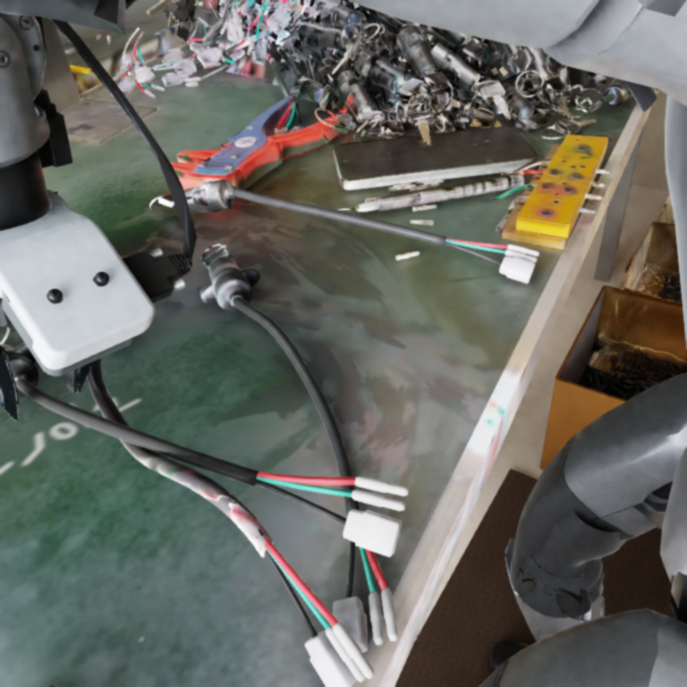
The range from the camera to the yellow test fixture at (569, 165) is 522 millimetres.
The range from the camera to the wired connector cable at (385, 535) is 255 millimetres.
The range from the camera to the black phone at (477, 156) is 570 millimetres.
